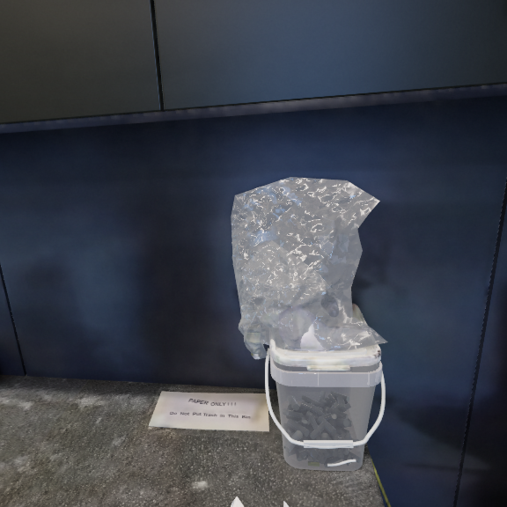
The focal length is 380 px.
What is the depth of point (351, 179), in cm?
78.4
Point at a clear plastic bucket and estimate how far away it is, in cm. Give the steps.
Pixel: (339, 439)
Edges: (267, 405), (381, 420)
Span in the image = sqrt((381 - 267)^2 + (420 - 405)^2) = 115 px
Physical span ≈ 20.4 cm
Depth = focal length * physical span / span in the image = 380 * 20.4 / 115 = 67.4 cm
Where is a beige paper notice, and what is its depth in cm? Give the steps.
Pixel: (190, 407)
Edges: (155, 409), (268, 412)
Span in the image = sqrt((268 - 155)^2 + (412 - 409)^2) = 113 px
Physical span ≈ 26.8 cm
Depth = focal length * physical span / span in the image = 380 * 26.8 / 113 = 90.1 cm
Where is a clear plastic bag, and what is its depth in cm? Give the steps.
Pixel: (311, 287)
Edges: (303, 177), (313, 351)
Span in the image = sqrt((313 - 303)^2 + (351 - 177)^2) = 174 px
Physical span ≈ 33.7 cm
Depth = focal length * physical span / span in the image = 380 * 33.7 / 174 = 73.6 cm
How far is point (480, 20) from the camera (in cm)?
41.2
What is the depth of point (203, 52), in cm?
46.8
